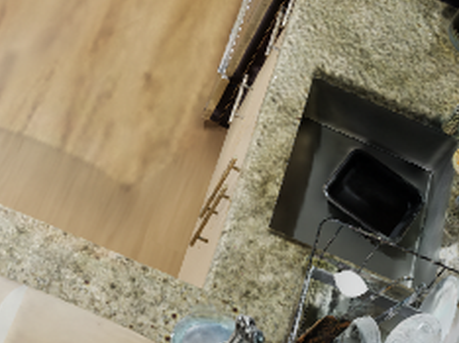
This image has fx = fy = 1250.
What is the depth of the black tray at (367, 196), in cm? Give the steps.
Physical span ≈ 21.4 cm
Edges: (336, 170), (411, 224)
Apparent span = √((411 − 336)² + (224 − 170)²) = 92 px
Distance from the camera = focal length × physical span ÷ apparent span = 1250 × 21.4 ÷ 92 = 290.8 cm
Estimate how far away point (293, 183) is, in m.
2.928
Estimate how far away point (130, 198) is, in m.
3.623
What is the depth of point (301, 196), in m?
2.912
